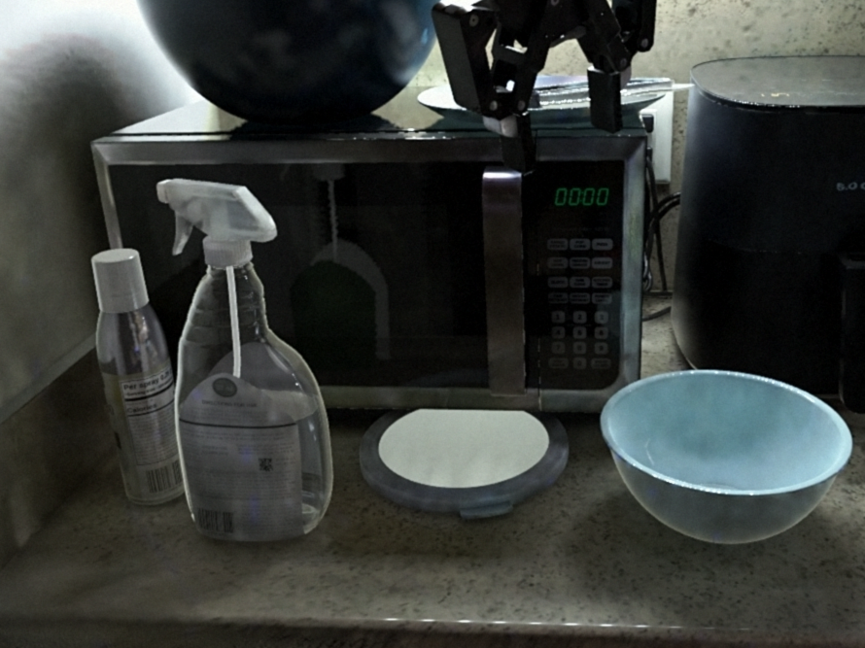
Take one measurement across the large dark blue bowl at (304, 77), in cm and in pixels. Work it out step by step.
Actual size: about 23.2 cm
Edge pixels: (161, 54), (434, 45)
Size in pixels = sqrt((434 - 161)^2 + (54 - 45)^2) = 273 px
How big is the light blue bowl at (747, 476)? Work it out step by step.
Actual size: about 16.6 cm
Edge pixels: (613, 457), (850, 457)
Size in pixels = 850 - 613 = 237 px
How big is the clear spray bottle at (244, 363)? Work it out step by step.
Actual size: about 21.4 cm
Edge pixels: (234, 266), (264, 540)
Size in pixels = sqrt((264 - 234)^2 + (540 - 266)^2) = 276 px
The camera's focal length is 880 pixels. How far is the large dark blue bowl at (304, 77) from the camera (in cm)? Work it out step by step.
Depth = focal length * actual size / size in pixels = 880 * 23.2 / 273 = 74.8 cm
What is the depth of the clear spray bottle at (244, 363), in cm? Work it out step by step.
Depth = focal length * actual size / size in pixels = 880 * 21.4 / 276 = 68.2 cm
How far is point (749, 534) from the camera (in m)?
0.612
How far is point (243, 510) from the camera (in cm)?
66.6
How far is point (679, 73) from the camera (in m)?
1.034
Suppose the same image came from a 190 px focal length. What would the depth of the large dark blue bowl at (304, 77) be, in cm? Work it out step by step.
Depth = focal length * actual size / size in pixels = 190 * 23.2 / 273 = 16.1 cm
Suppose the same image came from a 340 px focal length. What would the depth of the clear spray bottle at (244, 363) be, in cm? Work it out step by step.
Depth = focal length * actual size / size in pixels = 340 * 21.4 / 276 = 26.4 cm
